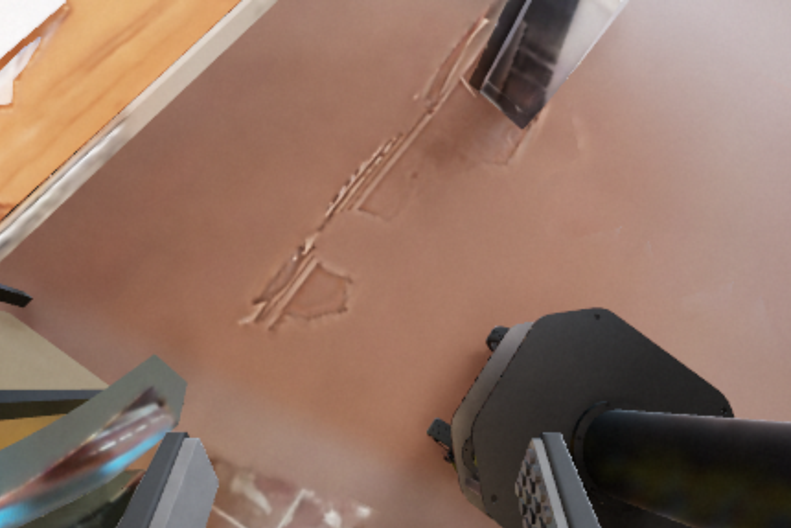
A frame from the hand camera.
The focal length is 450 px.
sideways offset of the spot at pixel (8, 10) from fingertips (mm):
219 to the left
the spot at pixel (8, 10) forward offset from fingertips along the gripper's pointing direction (mm):
235
